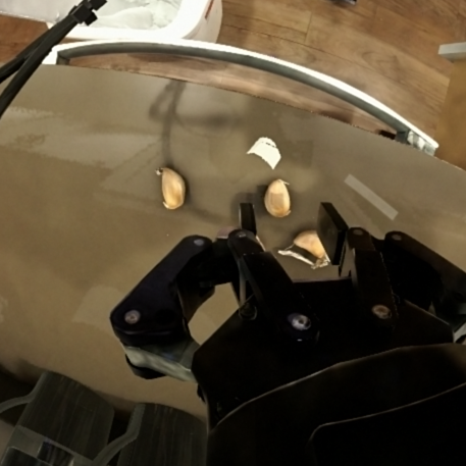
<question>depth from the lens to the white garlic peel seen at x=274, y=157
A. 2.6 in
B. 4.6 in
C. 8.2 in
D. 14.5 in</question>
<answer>C. 8.2 in</answer>
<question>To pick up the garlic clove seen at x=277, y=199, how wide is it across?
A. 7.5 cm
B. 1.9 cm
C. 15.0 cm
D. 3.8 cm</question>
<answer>B. 1.9 cm</answer>
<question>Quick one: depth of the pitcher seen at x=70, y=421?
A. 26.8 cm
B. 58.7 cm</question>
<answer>A. 26.8 cm</answer>
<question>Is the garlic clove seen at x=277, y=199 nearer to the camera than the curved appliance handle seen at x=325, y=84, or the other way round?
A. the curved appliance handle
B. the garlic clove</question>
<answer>B. the garlic clove</answer>
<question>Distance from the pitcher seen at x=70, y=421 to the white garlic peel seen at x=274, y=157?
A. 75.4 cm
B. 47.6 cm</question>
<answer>B. 47.6 cm</answer>
